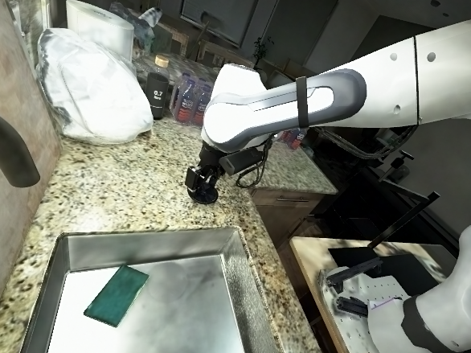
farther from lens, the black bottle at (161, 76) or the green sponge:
The black bottle.
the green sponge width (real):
7.7 centimetres.
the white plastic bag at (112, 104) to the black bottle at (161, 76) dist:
27.9 centimetres.
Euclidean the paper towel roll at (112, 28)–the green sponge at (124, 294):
69.4 centimetres.
